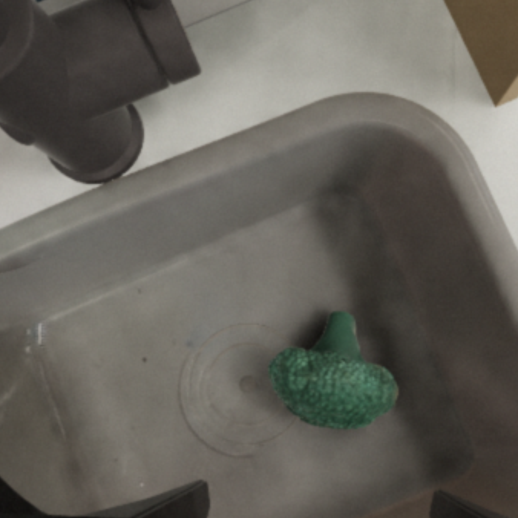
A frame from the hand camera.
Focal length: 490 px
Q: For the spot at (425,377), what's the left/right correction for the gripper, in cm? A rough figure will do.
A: right: 5
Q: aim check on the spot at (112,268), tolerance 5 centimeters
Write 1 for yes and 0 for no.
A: 0
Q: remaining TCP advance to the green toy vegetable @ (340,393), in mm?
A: 42
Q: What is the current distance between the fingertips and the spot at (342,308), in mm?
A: 102
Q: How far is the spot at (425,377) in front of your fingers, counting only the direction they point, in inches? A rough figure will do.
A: 3
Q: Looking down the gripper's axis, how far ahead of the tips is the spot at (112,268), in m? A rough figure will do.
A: 0.09
